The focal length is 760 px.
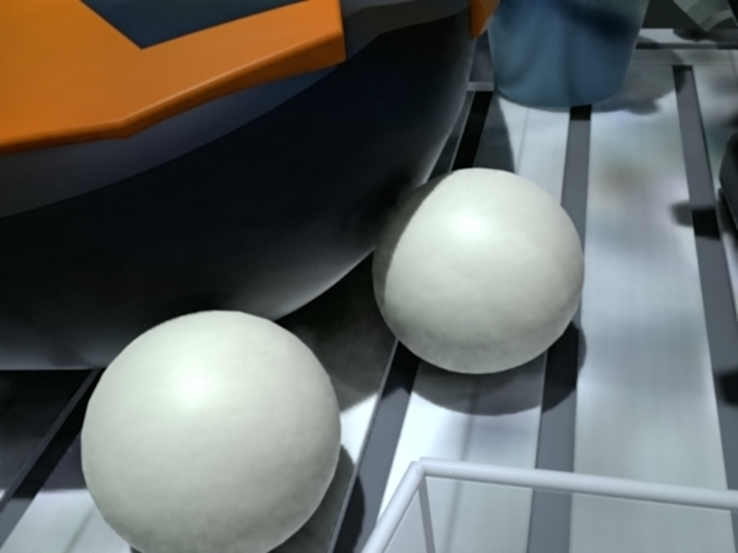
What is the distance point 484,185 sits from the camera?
7.56 inches

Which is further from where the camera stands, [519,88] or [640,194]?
[519,88]

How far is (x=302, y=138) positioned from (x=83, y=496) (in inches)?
4.38

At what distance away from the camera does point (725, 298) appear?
0.237m

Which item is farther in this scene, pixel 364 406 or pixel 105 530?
pixel 364 406

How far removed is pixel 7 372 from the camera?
0.236 m

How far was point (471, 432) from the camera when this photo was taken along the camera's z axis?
7.92 inches

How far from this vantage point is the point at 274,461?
14.9 centimetres

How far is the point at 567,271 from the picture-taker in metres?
0.189

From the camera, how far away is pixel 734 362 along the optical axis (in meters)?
0.216

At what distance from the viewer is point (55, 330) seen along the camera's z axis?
0.571 ft

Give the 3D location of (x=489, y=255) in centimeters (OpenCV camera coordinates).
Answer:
(2.9, -0.5, 18.2)

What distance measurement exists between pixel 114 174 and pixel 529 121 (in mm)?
224

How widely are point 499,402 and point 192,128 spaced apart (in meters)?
0.112

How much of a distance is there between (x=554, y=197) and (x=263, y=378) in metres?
0.167

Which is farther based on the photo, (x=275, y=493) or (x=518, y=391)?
(x=518, y=391)

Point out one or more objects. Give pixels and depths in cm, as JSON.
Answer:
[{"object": "white ball", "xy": [510, 256], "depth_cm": 18.2}]

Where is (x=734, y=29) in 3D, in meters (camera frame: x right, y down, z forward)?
(0.186, -0.126, 0.386)
